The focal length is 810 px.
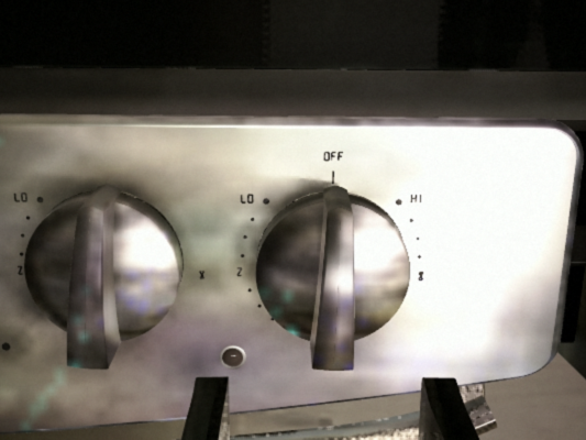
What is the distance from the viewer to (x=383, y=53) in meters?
0.271

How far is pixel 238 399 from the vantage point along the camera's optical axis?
0.979 feet

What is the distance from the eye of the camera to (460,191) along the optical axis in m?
0.272

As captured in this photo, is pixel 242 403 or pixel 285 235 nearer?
pixel 285 235

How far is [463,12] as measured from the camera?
0.273 m

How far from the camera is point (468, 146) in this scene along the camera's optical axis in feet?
0.876

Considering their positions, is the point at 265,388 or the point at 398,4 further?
the point at 265,388

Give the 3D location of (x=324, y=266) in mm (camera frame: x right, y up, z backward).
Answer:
(10, -14, -242)

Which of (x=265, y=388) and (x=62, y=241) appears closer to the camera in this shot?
(x=62, y=241)

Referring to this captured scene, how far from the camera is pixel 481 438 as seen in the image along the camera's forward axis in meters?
1.155

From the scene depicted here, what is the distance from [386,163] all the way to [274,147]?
3.8 cm

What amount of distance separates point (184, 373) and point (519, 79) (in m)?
0.156

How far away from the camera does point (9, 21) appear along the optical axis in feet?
0.890

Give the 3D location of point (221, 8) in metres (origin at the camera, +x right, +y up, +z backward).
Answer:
(-0.024, 0.071, -0.273)

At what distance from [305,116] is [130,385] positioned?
0.118 meters

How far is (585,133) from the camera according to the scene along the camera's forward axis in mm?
283

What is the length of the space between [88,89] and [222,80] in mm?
45
